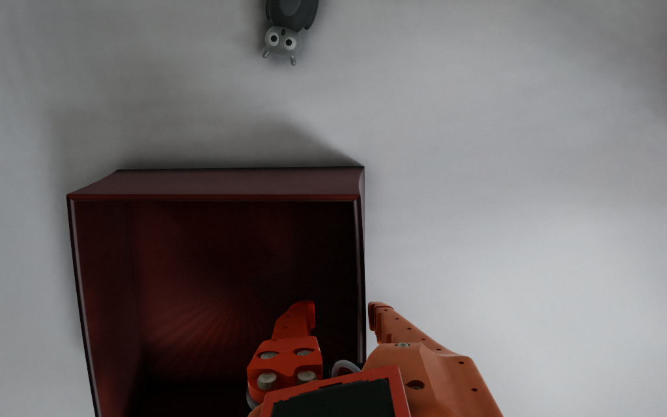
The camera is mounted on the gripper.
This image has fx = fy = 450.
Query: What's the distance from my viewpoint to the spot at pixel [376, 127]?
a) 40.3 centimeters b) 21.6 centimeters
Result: b
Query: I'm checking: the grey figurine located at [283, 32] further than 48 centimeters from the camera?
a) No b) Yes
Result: a
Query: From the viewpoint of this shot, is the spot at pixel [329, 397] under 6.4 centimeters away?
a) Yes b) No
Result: b
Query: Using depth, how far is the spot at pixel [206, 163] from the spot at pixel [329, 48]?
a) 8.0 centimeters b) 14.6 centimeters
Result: a
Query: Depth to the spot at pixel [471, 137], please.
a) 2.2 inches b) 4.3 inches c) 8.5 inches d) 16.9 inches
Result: c
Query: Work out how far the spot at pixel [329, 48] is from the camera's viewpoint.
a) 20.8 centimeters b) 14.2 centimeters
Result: a
